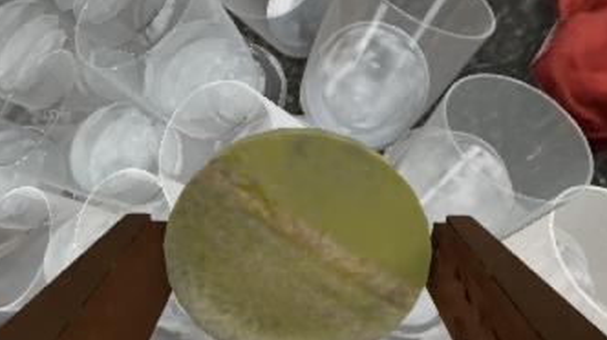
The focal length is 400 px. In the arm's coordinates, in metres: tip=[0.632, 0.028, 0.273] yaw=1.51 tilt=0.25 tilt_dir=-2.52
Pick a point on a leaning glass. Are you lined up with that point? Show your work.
Leaning glass: pixel (138, 68)
Spot straight below the gripper: (349, 142)
Gap right in the image ≈ -0.100 m
Gap up in the image ≈ 0.045 m
Image right, in the arm's axes = (cos(yaw), sin(yaw)) = (cos(1.51), sin(1.51)) = (0.061, 0.998)
Image up, in the arm's axes = (-sin(yaw), cos(yaw)) = (-0.998, 0.061)
Move = gap right × image right + gap up × image up = -0.100 × (0.061, 0.998) + 0.045 × (-0.998, 0.061) = (-0.051, -0.097) m
Goal = tip + move = (0.632, 0.028) + (-0.051, -0.097) = (0.581, -0.069) m
Length of the move = √((-0.051)² + (-0.097)²) = 0.110 m
Lined up (within 0.02 m)? 0.110 ≥ 0.02, so no
